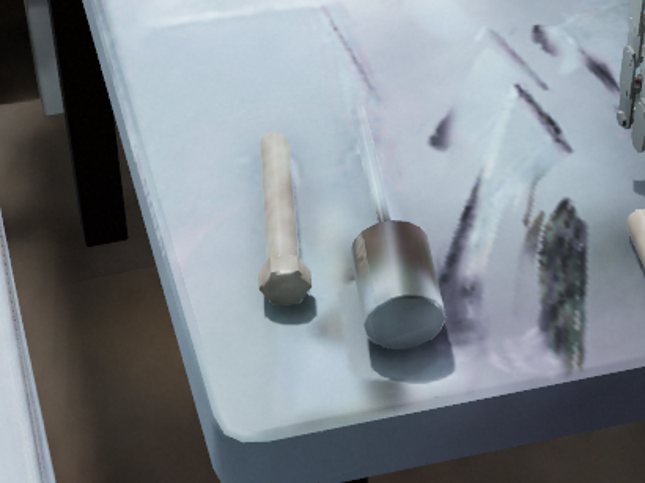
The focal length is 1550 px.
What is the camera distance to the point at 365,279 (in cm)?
44.8

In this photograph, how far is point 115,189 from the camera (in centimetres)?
139.9

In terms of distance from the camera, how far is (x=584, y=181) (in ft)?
1.654

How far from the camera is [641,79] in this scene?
482 millimetres

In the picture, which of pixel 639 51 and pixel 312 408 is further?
pixel 639 51

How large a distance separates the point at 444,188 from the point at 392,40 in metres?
0.078

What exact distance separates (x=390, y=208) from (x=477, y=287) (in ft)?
0.139

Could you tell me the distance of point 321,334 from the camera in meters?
0.458

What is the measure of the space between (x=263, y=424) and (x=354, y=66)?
16.0 cm

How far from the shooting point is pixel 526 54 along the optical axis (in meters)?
0.550

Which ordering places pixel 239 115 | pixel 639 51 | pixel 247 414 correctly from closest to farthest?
pixel 247 414, pixel 639 51, pixel 239 115

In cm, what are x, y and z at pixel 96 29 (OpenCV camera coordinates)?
(-8.3, -7.8, 56.9)

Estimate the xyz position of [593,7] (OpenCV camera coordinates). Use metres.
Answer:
(0.100, -0.086, 0.570)

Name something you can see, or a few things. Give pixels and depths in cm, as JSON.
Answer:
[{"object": "metallic cylinder", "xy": [408, 294], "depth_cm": 43.7}]

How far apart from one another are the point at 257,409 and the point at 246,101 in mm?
134

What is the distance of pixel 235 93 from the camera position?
534 millimetres

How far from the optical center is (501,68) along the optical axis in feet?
1.786

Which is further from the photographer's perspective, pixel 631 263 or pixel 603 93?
pixel 603 93
